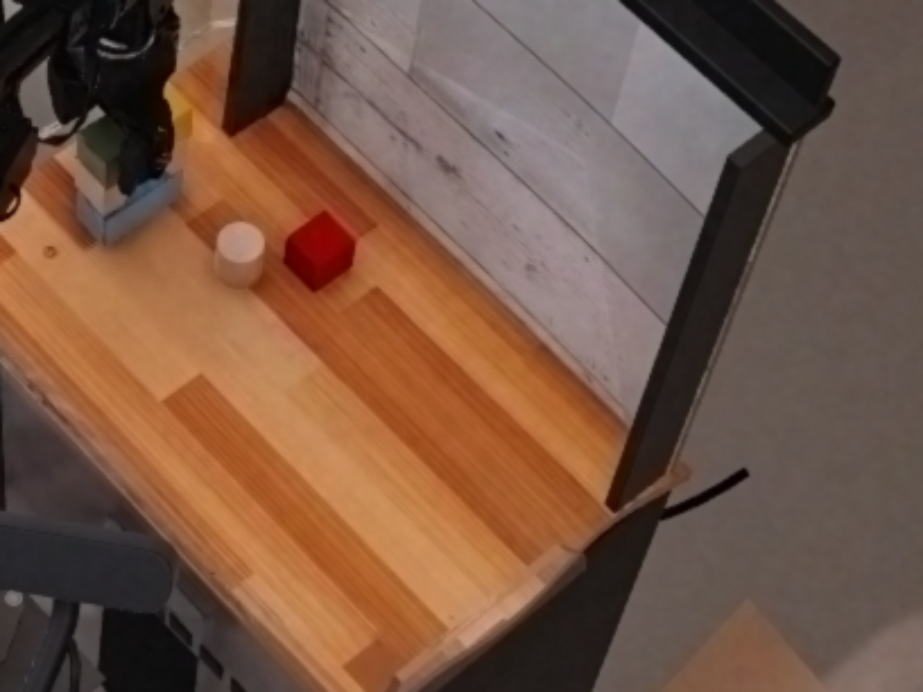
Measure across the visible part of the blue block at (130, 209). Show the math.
True size ~ 6.1 cm
Edges: (79, 220), (176, 200)
Apparent size = sqrt((176 - 79)**2 + (220 - 200)**2) = 99 px
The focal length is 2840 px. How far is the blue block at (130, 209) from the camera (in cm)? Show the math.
Distance = focal length * true size / apparent size = 2840 * 6.1 / 99 = 175.0 cm
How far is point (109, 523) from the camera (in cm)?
170.8
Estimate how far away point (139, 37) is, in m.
1.537
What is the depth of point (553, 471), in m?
1.629
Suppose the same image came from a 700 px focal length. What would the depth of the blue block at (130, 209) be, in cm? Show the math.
Distance = focal length * true size / apparent size = 700 * 6.1 / 99 = 43.1 cm
